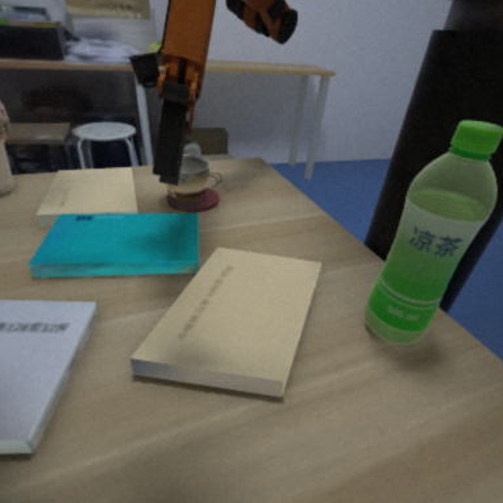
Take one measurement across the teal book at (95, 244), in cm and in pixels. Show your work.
Physical size ~ 19.6 cm
Endpoints: (39, 246), (198, 241)
Apparent size = sqrt((198 - 39)**2 + (246 - 241)**2) = 159 px
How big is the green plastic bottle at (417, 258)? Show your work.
Physical size ~ 18.8 cm
Endpoints: (376, 334), (476, 152)
Apparent size = sqrt((476 - 376)**2 + (334 - 152)**2) = 208 px
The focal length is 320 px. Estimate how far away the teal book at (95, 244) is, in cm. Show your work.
Distance from the camera = focal length * physical size / apparent size = 320 * 19.6 / 159 = 39.4 cm
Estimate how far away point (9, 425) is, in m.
0.230
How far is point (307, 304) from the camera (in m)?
0.346
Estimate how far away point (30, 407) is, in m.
0.241
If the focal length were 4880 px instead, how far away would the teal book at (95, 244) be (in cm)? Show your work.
Distance from the camera = focal length * physical size / apparent size = 4880 * 19.6 / 159 = 601.6 cm
